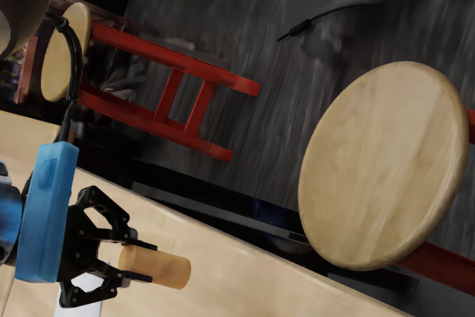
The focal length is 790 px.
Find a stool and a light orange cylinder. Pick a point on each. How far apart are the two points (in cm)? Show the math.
Stool: pixel (164, 128), depth ≈ 273.4 cm
Light orange cylinder: pixel (154, 265), depth ≈ 89.1 cm
Gap across the image ≈ 37.9 cm
Depth gap = 273.4 - 89.1 = 184.3 cm
Straight-line distance = sqrt(gap across the image^2 + depth gap^2) = sqrt(37.9^2 + 184.3^2) = 188.2 cm
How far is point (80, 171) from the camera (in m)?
1.406
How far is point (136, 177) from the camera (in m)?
1.648
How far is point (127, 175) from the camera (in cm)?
163.8
